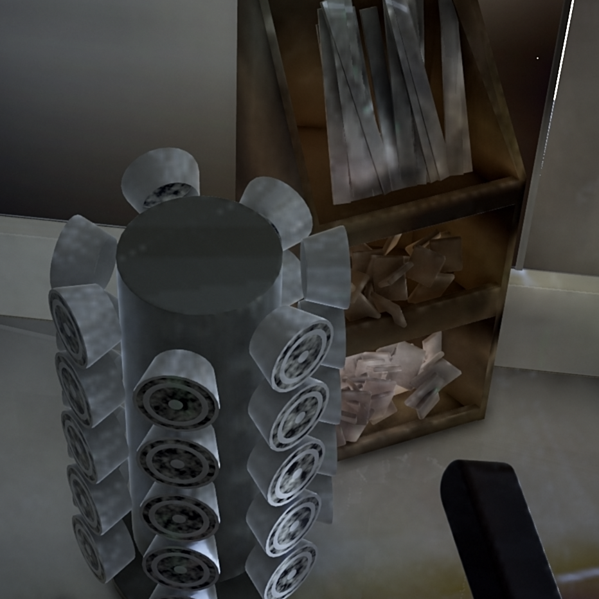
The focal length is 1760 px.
depth at the pod carousel at [198, 290] - 109 cm
the point at [418, 568] to the pod carousel at [198, 290] straight line - 37 cm
the point at [180, 359] camera range - 107 cm
larger camera distance the point at [466, 357] or the point at [276, 569] - the point at [466, 357]
the point at [301, 180] depth estimate - 120 cm
the point at [418, 568] observed depth - 135 cm
